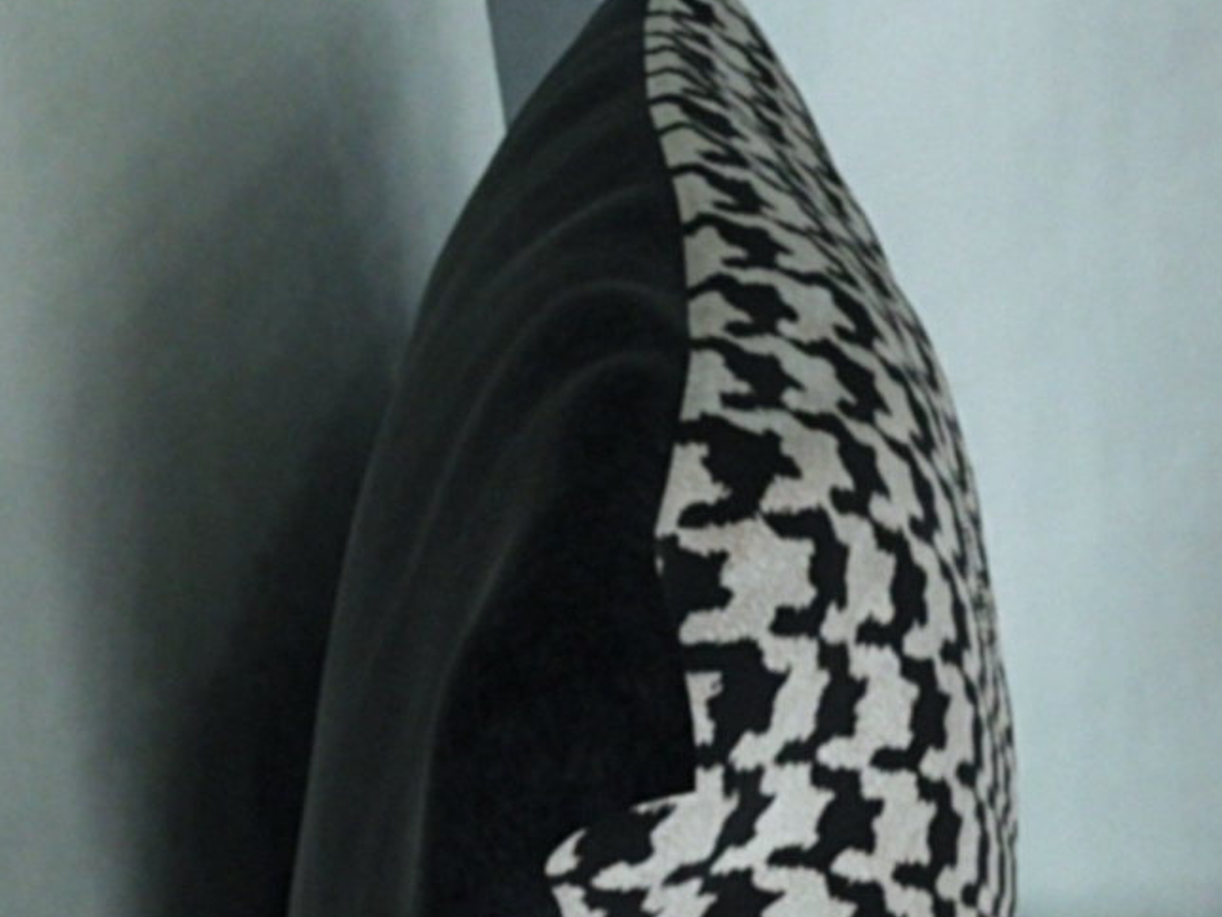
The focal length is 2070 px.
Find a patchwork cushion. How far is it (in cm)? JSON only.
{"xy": [558, 891], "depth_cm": 17.7}
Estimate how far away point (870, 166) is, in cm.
64.3
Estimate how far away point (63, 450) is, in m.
0.268
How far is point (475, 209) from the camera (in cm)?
36.1
